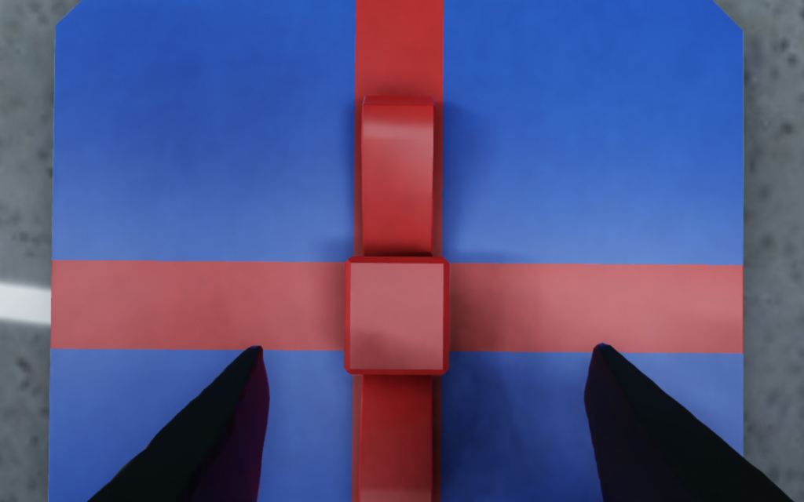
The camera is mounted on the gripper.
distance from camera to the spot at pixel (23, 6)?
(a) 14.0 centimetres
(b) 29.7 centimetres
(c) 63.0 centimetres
(a)
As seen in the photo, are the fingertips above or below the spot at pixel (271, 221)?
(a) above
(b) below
(b)
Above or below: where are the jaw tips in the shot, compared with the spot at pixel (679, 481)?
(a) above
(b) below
(a)
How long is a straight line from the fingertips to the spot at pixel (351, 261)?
2.1 centimetres
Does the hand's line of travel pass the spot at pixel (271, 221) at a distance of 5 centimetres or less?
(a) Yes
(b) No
(a)
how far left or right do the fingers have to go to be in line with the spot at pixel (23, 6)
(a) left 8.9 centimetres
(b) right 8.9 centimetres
(a)
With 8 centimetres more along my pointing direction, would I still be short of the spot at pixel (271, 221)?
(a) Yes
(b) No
(b)
